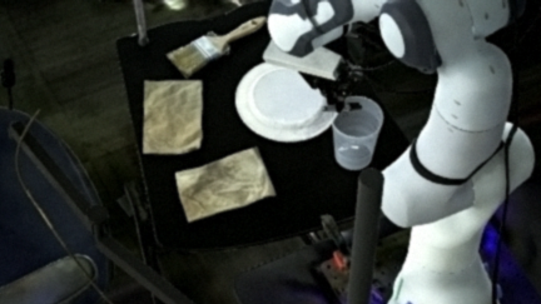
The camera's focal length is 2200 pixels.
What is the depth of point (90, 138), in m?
4.804
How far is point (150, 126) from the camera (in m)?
3.952
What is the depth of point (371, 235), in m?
2.945
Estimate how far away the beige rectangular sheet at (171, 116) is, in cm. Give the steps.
Actual span: about 10.3 cm
Endpoints: (144, 116), (201, 116)
Span in pixels = 201 - 144 = 57 px
Distance = focal length * actual span / span in pixels = 2200 * 10.3 / 57 = 397.5 cm
